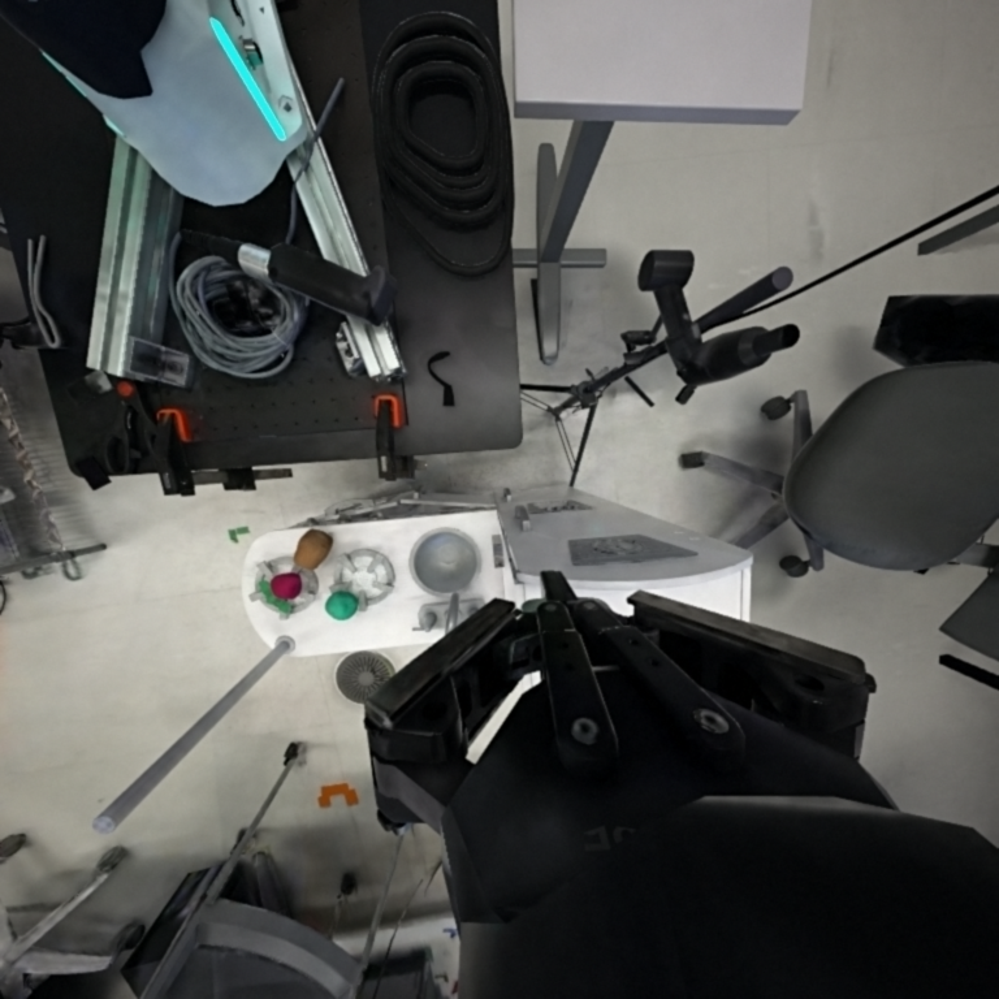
Measured along the approach axis, the fingertips are short of the door seen at (589,556) by 174 millimetres.
In the pointing direction, the distance still to close between the jaws and pixel (290,367) is 269 millimetres.
The left-right offset of pixel (364,375) with respect to the end effector is 193 millimetres left.
The straight-line distance between the gripper tips and pixel (695,569) is 210 millimetres.
